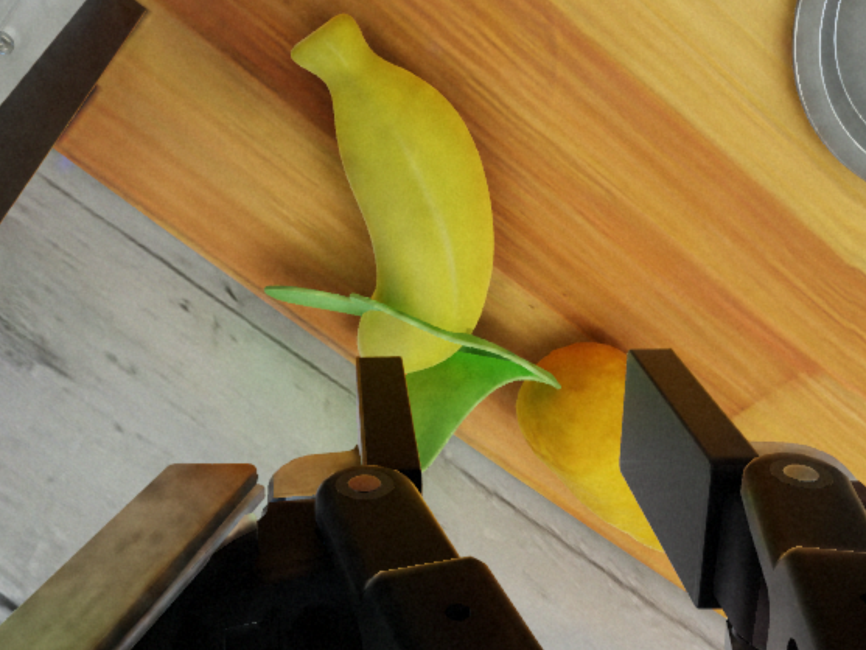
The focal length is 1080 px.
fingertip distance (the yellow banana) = 8 centimeters
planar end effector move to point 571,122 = right 3 centimeters, then up 3 centimeters
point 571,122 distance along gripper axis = 9 centimeters
